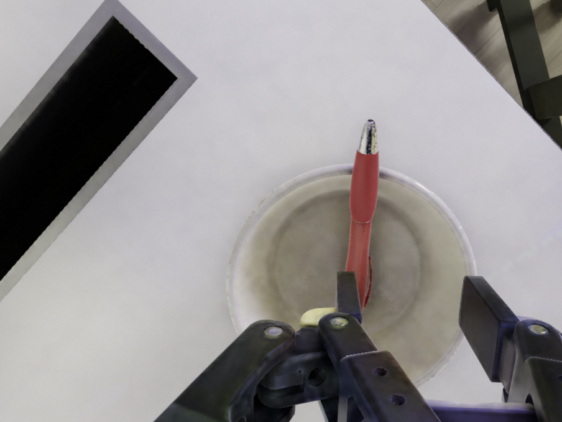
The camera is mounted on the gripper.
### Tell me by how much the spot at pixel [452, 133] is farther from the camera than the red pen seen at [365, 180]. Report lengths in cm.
6.3 cm

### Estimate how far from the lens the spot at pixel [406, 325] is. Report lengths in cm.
25.0 cm

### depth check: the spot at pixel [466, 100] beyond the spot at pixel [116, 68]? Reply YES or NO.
NO

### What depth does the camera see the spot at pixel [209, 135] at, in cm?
27.3 cm

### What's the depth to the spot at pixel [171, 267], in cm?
28.8 cm

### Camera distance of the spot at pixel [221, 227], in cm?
28.0 cm

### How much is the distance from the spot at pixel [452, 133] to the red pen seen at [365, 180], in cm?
10.0 cm

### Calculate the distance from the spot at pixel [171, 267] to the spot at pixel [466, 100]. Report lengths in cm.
21.9 cm

